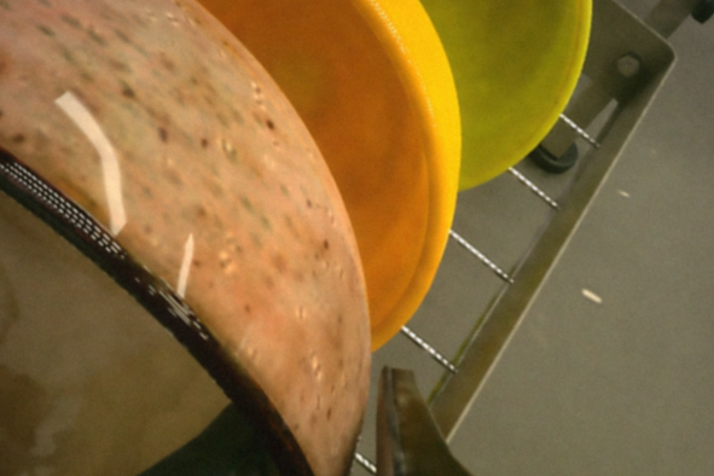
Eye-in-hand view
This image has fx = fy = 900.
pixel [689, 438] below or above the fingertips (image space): below
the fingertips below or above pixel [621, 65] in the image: below
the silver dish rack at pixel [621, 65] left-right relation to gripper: right
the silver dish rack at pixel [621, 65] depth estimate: 31.4 centimeters
